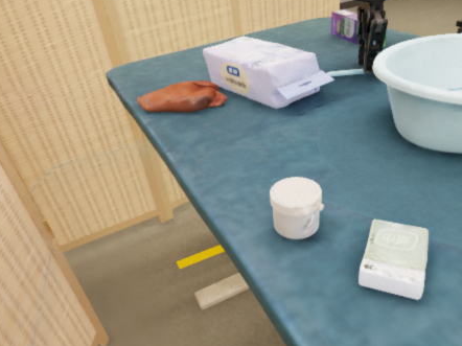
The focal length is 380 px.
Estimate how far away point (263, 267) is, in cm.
37.7
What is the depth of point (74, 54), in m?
1.22
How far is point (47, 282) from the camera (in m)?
0.96
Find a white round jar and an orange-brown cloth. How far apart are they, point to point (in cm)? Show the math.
White round jar: pixel (294, 232), depth: about 39.4 cm
Orange-brown cloth: pixel (159, 99), depth: about 71.0 cm
Gap in the image plane: about 30.2 cm
Depth gap = 71.0 - 39.4 = 31.6 cm
Total distance = sqrt(gap in the image plane^2 + depth gap^2) = sqrt(30.2^2 + 31.6^2) = 43.7 cm
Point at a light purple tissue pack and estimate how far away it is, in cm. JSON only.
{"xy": [287, 75], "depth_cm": 64.3}
